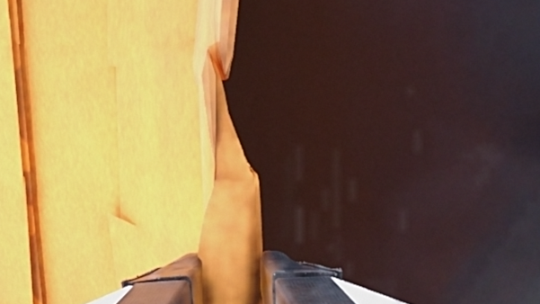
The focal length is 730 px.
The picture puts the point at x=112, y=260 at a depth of 333 mm.
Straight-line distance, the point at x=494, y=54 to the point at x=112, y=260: 205 mm.
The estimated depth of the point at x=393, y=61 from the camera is 219 mm.
